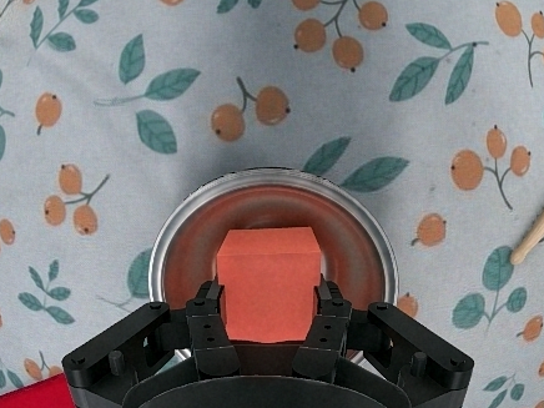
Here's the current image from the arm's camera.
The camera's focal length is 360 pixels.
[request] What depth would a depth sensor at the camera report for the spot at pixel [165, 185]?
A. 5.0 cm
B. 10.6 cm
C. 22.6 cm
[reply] C. 22.6 cm
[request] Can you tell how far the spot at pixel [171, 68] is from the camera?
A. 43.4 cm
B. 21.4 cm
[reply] B. 21.4 cm
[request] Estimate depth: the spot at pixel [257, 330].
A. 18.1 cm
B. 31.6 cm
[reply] A. 18.1 cm
